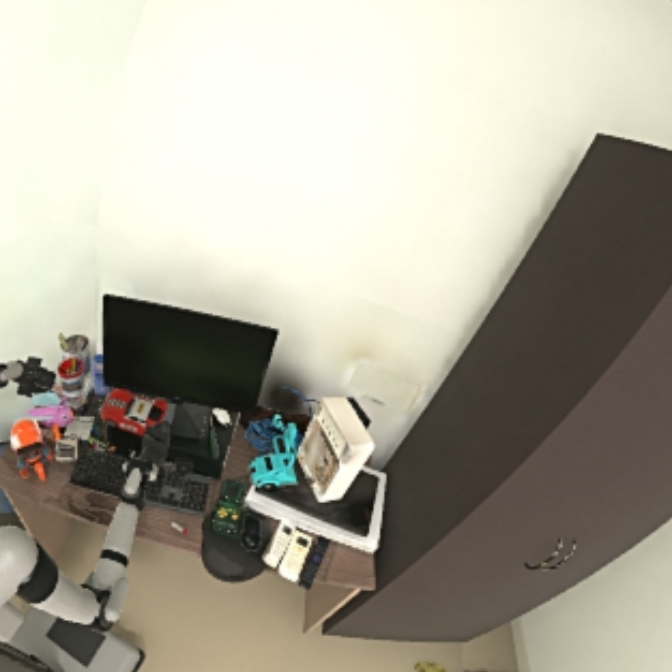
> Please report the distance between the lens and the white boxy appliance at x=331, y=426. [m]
1.014 meters
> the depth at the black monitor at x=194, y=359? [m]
0.981 meters
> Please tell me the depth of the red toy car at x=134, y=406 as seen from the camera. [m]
0.985 meters
